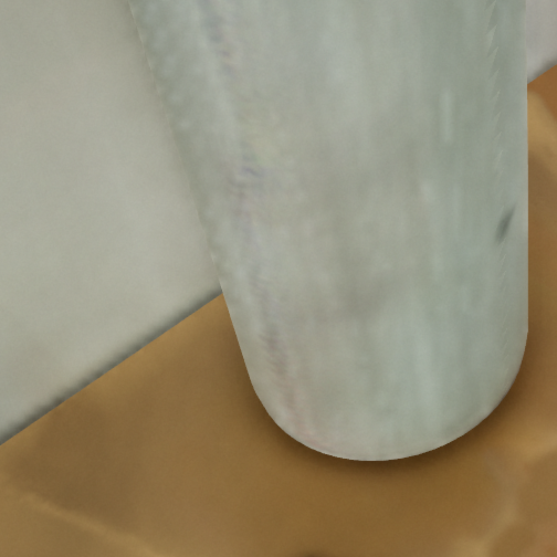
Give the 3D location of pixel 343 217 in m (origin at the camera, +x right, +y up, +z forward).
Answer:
(0.009, 0.009, 0.174)

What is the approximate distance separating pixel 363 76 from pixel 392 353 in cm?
5.8

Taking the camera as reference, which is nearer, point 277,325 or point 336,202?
point 336,202

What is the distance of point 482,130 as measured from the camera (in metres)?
0.174

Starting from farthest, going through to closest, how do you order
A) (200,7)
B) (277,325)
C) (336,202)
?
(277,325) → (336,202) → (200,7)

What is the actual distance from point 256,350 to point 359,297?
0.100 feet

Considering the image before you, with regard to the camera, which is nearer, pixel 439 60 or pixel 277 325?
pixel 439 60

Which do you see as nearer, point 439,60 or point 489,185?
point 439,60

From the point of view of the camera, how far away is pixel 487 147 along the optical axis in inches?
6.99

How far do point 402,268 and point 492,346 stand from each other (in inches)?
1.39

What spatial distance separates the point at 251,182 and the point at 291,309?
0.028 meters

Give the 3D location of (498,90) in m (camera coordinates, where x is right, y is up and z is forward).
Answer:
(0.031, 0.026, 0.173)

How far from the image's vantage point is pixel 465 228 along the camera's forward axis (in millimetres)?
185

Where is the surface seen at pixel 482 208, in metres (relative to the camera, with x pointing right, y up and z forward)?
(0.031, 0.011, 0.185)

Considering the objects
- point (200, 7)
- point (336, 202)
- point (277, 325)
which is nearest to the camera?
point (200, 7)

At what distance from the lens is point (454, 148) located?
0.564ft

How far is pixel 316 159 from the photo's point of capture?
166mm

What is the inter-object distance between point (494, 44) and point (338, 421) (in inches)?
3.03

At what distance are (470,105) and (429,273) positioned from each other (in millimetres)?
30

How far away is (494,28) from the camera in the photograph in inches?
6.47

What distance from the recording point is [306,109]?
159mm

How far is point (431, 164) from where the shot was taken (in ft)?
0.562

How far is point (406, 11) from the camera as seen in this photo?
0.495 ft
